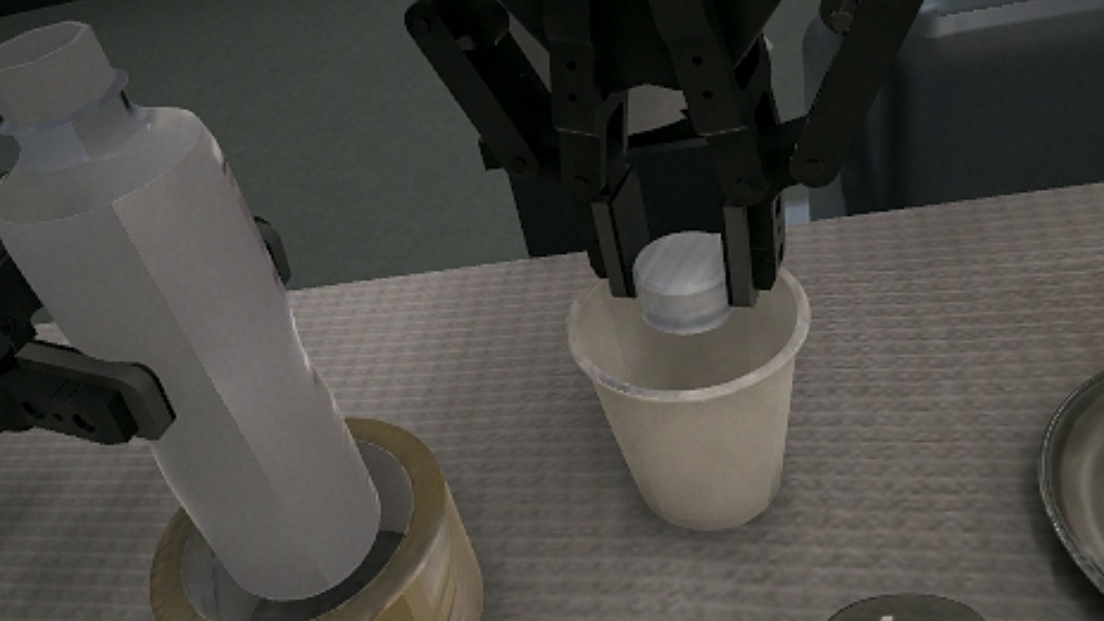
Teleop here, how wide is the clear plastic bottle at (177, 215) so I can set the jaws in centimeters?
4.8 centimeters.
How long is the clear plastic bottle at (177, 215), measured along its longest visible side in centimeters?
17.4 centimeters.
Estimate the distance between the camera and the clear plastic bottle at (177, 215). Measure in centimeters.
21.5 centimeters.
